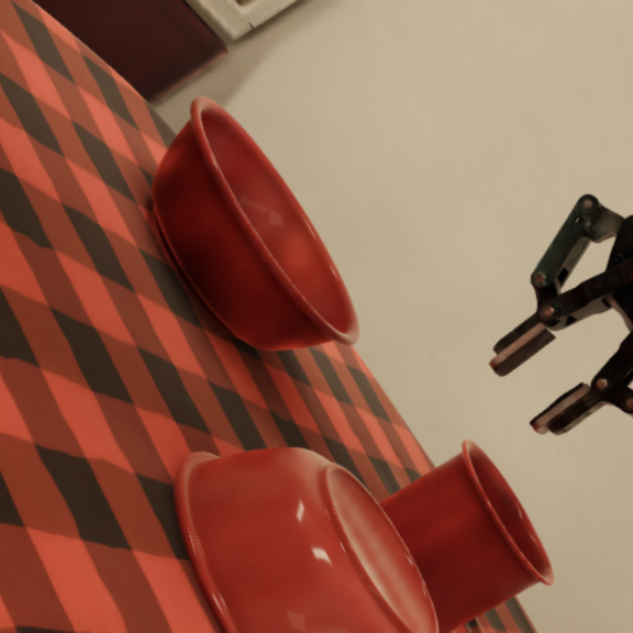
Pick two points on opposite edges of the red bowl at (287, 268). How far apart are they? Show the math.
True size ≈ 13.5 cm
Edge pixels: (174, 138), (309, 347)
Size in the image = √((309 - 174)² + (347 - 138)²) = 249 px
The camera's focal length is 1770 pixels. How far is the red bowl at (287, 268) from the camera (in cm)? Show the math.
Distance from the camera = focal length × true size / size in the image = 1770 × 13.5 / 249 = 96.0 cm
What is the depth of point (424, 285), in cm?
155.9
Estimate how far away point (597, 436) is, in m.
1.435
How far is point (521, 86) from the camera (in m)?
1.596
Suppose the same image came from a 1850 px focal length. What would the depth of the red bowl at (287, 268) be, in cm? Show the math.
Distance from the camera = focal length × true size / size in the image = 1850 × 13.5 / 249 = 100.3 cm
